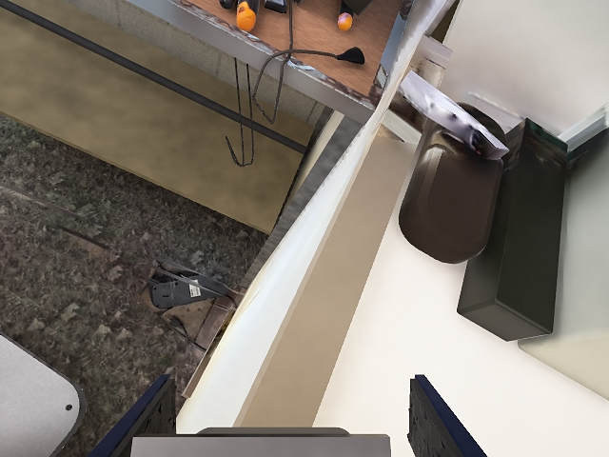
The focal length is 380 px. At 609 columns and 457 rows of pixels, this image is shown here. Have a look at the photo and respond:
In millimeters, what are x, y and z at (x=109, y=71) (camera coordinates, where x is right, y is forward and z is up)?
(-635, 1247, 511)

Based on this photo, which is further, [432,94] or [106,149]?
[106,149]

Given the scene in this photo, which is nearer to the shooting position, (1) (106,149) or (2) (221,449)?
(2) (221,449)

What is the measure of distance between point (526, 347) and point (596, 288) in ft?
0.289

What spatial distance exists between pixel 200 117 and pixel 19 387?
2.934 feet

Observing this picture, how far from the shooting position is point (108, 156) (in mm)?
1131

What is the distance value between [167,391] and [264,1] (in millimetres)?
565

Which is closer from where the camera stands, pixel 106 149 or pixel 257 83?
pixel 257 83

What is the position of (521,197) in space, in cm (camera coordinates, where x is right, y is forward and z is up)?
(23.5, 41.3, 3.3)

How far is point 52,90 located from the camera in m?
1.158

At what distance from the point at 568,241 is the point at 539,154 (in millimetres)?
111

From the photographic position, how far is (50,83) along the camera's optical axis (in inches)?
45.90

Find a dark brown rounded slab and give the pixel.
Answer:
[450,231]

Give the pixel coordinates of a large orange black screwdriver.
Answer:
[245, 9]

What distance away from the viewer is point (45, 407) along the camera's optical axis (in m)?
0.785

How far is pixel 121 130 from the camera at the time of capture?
117.7cm

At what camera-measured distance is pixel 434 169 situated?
40.5 centimetres

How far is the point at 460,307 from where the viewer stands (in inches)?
15.36

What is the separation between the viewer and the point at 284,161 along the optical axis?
4.349 ft
